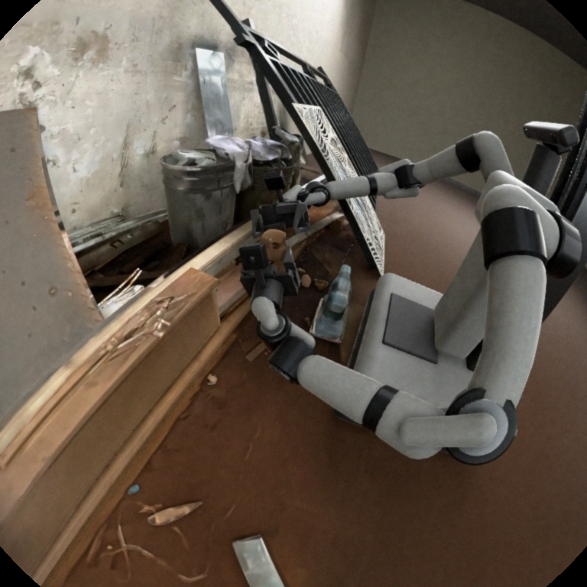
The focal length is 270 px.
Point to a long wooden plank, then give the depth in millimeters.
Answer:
(91, 430), 311 millimeters

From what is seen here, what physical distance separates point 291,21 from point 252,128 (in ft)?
3.202

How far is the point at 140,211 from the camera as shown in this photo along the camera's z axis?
102.8 centimetres

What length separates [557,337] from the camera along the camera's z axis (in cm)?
102.5

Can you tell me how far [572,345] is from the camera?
99.7 cm

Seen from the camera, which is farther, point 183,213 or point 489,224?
point 183,213

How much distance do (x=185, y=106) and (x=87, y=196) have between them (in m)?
0.623

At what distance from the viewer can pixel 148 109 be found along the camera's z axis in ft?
2.609

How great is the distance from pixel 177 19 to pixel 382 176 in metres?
1.092

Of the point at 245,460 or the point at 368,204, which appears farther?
the point at 368,204

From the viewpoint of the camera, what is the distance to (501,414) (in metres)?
0.194

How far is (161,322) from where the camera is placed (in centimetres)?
45.3

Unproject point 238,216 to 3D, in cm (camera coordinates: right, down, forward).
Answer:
(-26.5, -36.8, 122.4)

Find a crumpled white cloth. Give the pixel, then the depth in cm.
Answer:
(231, 150), 86.1 cm

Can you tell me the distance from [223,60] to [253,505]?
1743 millimetres

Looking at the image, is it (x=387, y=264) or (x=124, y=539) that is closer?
(x=124, y=539)

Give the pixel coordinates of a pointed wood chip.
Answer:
(182, 510)

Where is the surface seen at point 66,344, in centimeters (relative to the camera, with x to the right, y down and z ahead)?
(-50.2, 11.3, 43.4)

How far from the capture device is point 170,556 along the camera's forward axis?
0.302m

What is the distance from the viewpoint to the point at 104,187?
0.786 m
